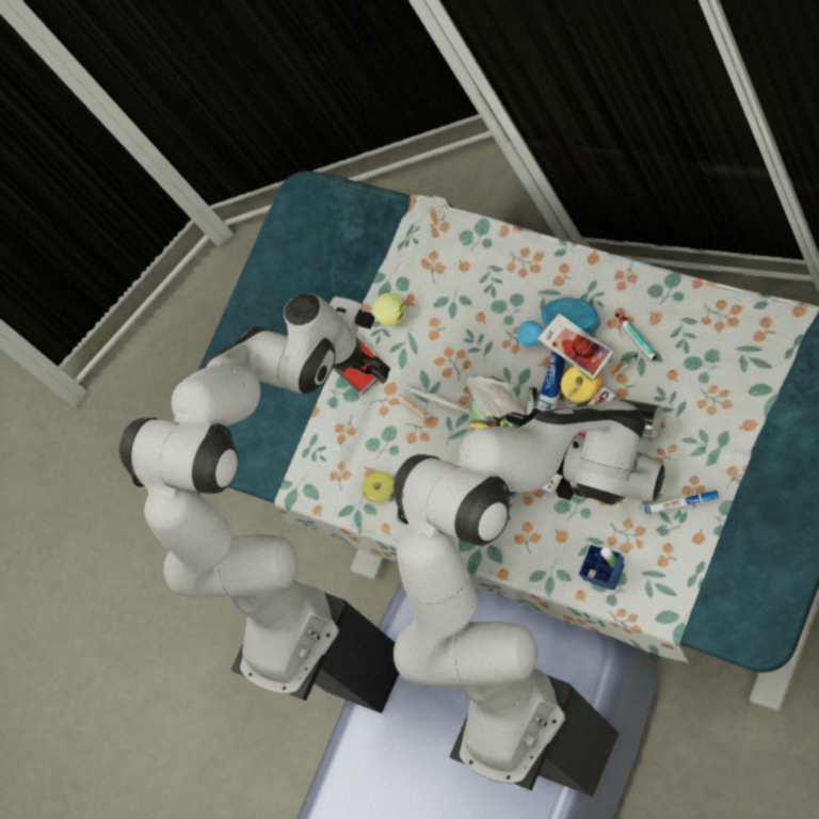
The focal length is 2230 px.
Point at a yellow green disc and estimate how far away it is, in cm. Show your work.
Location: (385, 478)
Edge pixels: (378, 471), (378, 503)
Size in pixels = 503 − 471 = 32 px
True size ≈ 6.6 cm
Distance = focal length × true size / size in pixels = 2230 × 6.6 / 32 = 459.9 cm
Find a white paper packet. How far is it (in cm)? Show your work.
Location: (497, 396)
Edge pixels: (476, 405), (512, 388)
Size in pixels = √((512 − 476)² + (405 − 388)²) = 40 px
True size ≈ 8.1 cm
Distance = focal length × true size / size in pixels = 2230 × 8.1 / 40 = 451.6 cm
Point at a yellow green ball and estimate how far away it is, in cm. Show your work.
Location: (387, 312)
Edge pixels: (389, 293), (389, 325)
Size in pixels = 325 − 293 = 32 px
True size ≈ 6.5 cm
Distance = focal length × true size / size in pixels = 2230 × 6.5 / 32 = 453.0 cm
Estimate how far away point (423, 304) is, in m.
4.592
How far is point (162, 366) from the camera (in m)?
5.633
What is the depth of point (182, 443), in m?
3.820
